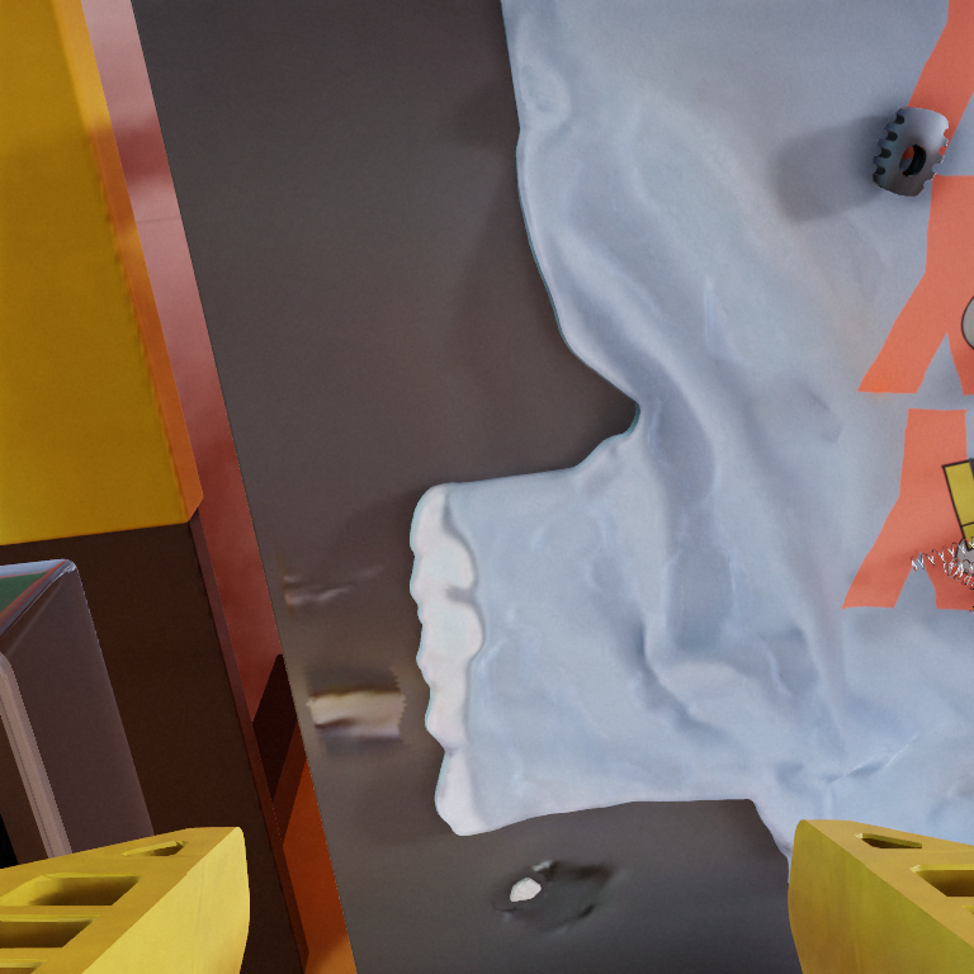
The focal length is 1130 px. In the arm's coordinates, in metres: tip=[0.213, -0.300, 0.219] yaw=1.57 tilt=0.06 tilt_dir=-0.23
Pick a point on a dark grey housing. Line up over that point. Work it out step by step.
Dark grey housing: at (907, 132)
Spot straight below the gripper: (511, 395)
Offset right in the picture ≈ 0.097 m
Offset up in the picture ≈ 0.071 m
Picture right, in the arm's axes = (cos(yaw), sin(yaw)) = (cos(1.57), sin(1.57)) = (0.001, 1.000)
Picture up, in the arm's axes = (-sin(yaw), cos(yaw)) = (-1.000, 0.001)
Move = offset right · picture right + offset up · picture up = 0.097 · (0.001, 1.000) + 0.071 · (-1.000, 0.001) = (-0.071, 0.097) m
Goal = tip + move = (0.213, -0.300) + (-0.071, 0.097) = (0.142, -0.203) m
Length of the move = √((-0.071)² + 0.097²) = 0.120 m
Lined up before moving (within 0.02 m)? 0.120 ≥ 0.02, so no
